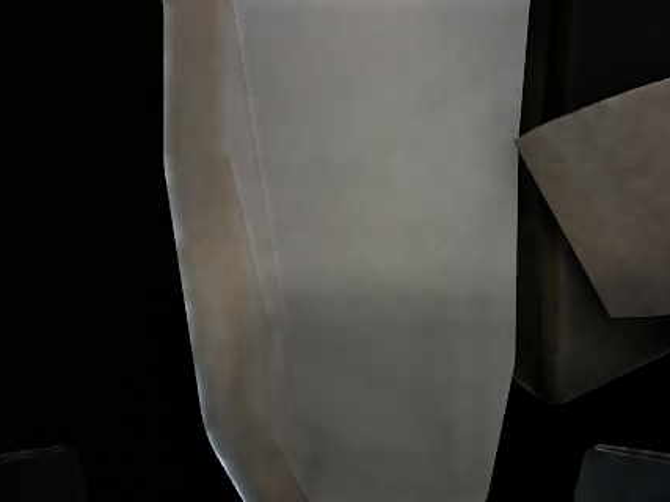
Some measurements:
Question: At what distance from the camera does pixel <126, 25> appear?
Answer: 19.8 cm

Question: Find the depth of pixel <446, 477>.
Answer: 12.0 cm

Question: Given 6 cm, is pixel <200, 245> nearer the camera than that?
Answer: No

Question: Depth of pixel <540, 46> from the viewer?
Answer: 13.5 cm

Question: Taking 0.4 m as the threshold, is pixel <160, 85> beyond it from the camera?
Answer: No

